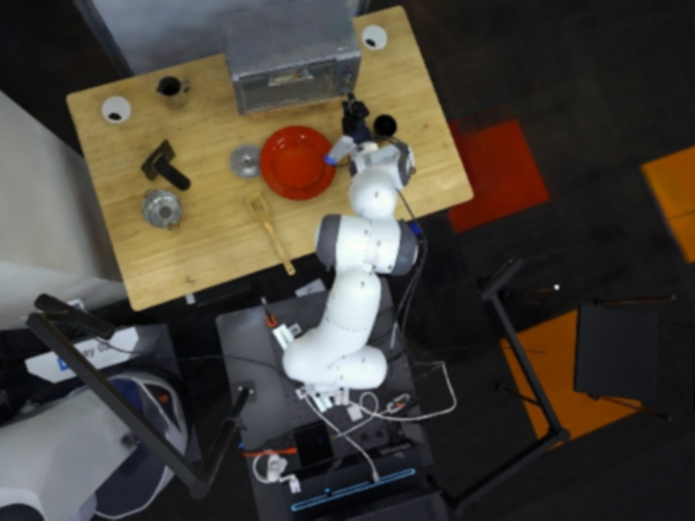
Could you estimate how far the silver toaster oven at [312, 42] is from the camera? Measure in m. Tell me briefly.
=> It's about 1.21m away.
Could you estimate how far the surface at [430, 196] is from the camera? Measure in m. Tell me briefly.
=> It's about 1.51m away.
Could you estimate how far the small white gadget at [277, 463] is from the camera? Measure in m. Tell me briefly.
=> It's about 1.31m away.
